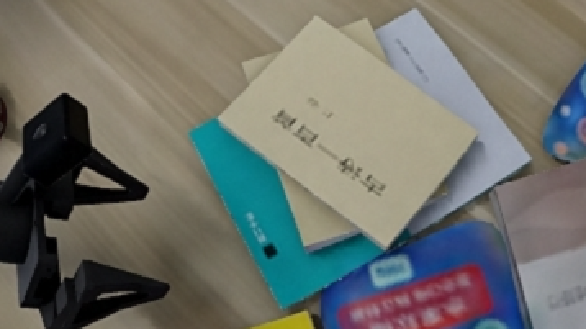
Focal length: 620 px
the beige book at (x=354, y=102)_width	0.191 m
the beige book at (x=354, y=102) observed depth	0.561 m
